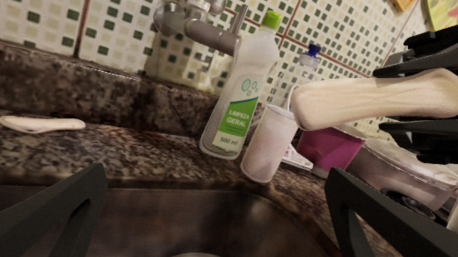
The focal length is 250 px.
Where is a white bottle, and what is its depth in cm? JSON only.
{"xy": [262, 55], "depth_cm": 35.9}
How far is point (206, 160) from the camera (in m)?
0.386
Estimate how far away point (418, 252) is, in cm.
6.3
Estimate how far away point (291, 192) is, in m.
0.391
